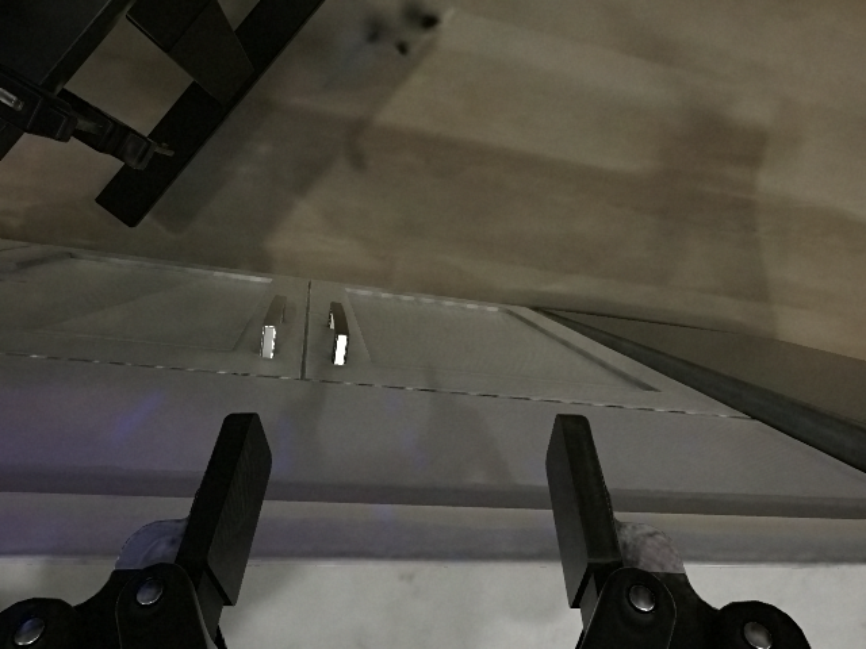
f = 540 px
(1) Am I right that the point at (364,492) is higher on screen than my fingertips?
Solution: no
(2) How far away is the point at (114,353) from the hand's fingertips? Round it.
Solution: 35cm
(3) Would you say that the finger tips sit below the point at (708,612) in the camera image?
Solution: no
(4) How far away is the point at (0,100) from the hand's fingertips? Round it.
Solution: 21cm
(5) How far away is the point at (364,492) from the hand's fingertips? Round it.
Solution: 14cm
